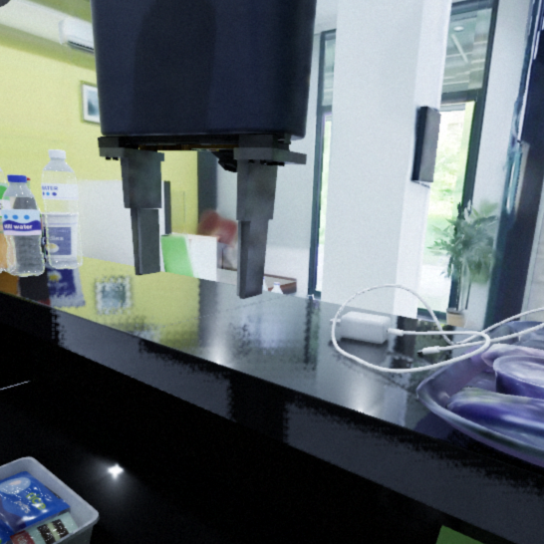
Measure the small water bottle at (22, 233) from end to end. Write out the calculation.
Real size ≈ 16.9 cm
Edge pixels: (17, 182), (26, 275)
Size in pixels = √((26 - 17)² + (275 - 182)²) = 93 px
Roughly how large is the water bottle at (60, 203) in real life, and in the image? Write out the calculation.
Real size ≈ 21.8 cm
Edge pixels: (57, 158), (65, 267)
Size in pixels = √((65 - 57)² + (267 - 158)²) = 109 px
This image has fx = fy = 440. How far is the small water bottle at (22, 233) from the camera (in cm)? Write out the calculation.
Distance from the camera = focal length × real size / size in pixels = 440 × 16.9 / 93 = 80.0 cm
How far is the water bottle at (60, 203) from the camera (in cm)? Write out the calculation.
Distance from the camera = focal length × real size / size in pixels = 440 × 21.8 / 109 = 88.0 cm
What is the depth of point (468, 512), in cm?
30.4
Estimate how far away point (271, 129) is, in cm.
23.4
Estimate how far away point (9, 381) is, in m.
1.287
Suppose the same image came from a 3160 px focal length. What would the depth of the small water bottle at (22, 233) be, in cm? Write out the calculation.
Distance from the camera = focal length × real size / size in pixels = 3160 × 16.9 / 93 = 574.2 cm
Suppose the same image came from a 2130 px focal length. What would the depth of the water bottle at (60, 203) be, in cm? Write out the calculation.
Distance from the camera = focal length × real size / size in pixels = 2130 × 21.8 / 109 = 426.0 cm
